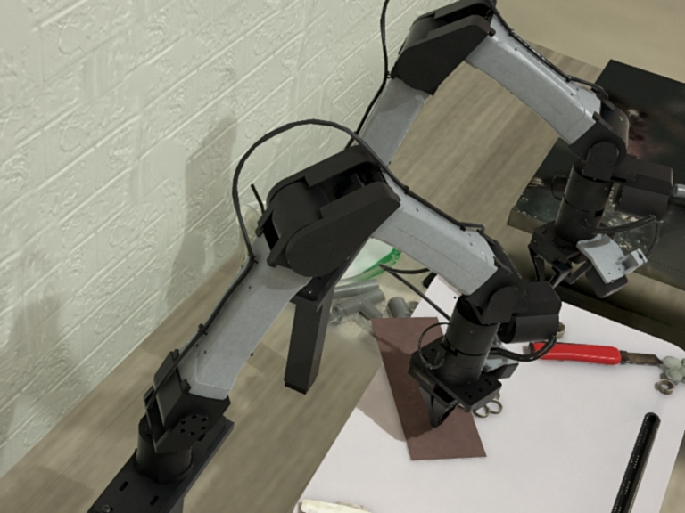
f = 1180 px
Q: Give an estimate of the distance between pixel <507, 402> and pixel <539, 427>. Use m.
A: 0.05
Q: Is pixel <183, 434> further back in the scene than pixel <676, 390>?
A: No.
Q: does pixel <515, 307> sit further than 2.3 m away from the lens
A: No.
Q: What depth does the camera see pixel <572, 450> at? Use m.
A: 1.53
Q: please estimate depth for pixel <507, 402>
Use m.
A: 1.58
Q: How far apart are pixel <676, 390> and pixel <515, 307> in real space, point to point? Use m.
A: 0.41
